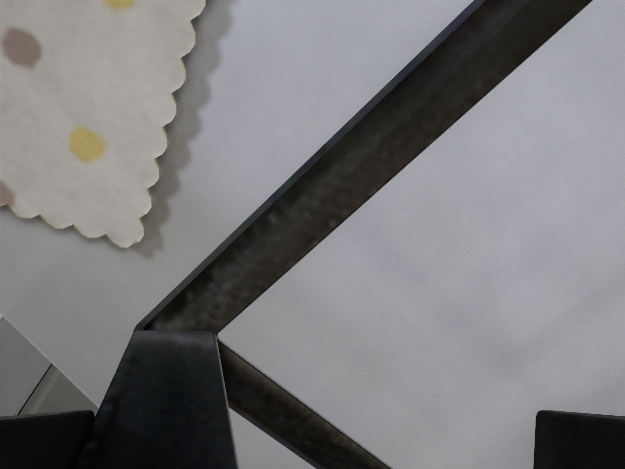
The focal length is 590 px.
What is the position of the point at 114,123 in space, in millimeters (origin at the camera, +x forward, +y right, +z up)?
(208, -69, 39)

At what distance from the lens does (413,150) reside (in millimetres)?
117

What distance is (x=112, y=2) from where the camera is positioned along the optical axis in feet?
0.624

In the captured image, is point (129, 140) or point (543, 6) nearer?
point (543, 6)

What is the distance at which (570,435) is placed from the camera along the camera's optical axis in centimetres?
9.9

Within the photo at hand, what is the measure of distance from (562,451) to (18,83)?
197mm

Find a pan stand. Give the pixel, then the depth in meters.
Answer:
[166,372], 0.124 meters

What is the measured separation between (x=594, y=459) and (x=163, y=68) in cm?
16.9

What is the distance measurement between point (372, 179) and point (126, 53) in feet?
0.388

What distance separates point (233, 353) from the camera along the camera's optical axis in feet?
0.462

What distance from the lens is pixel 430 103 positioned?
112mm

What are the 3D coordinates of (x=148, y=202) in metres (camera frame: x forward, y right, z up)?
(0.222, -0.061, 0.012)

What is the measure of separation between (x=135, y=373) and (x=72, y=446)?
22 mm

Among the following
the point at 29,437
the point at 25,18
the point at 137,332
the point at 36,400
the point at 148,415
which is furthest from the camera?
the point at 36,400

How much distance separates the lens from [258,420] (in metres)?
0.151

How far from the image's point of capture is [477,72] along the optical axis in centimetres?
11.0

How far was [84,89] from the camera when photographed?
20.3cm

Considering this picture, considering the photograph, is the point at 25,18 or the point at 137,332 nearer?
the point at 137,332
